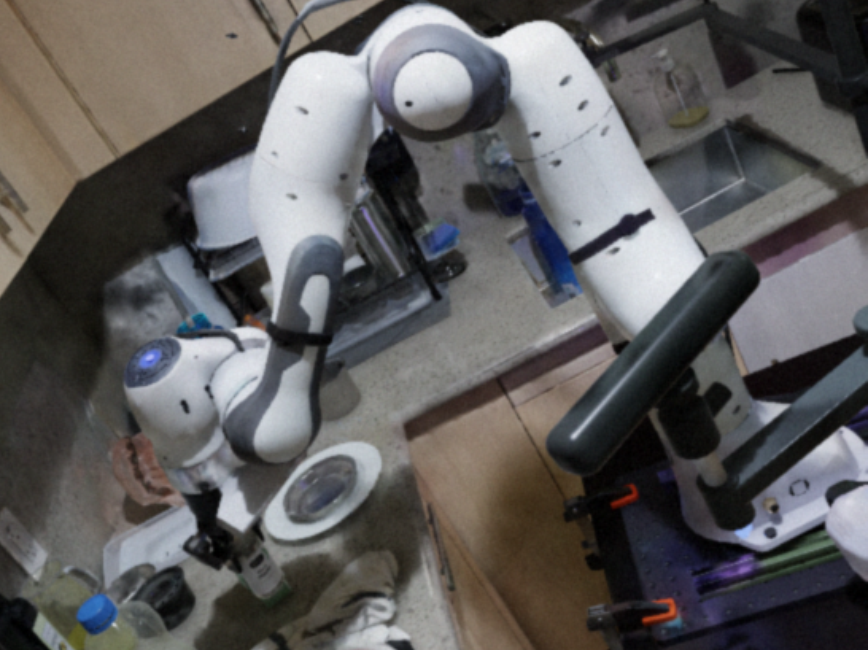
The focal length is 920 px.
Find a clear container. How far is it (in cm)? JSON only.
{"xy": [684, 83], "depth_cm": 192.3}
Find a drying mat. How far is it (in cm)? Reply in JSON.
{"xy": [380, 339], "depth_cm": 190.4}
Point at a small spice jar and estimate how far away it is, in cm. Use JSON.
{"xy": [261, 574], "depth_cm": 119.0}
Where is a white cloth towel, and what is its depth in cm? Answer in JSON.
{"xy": [369, 601], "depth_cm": 119.6}
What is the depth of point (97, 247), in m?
2.073
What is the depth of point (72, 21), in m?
1.595
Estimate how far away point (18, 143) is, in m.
1.528
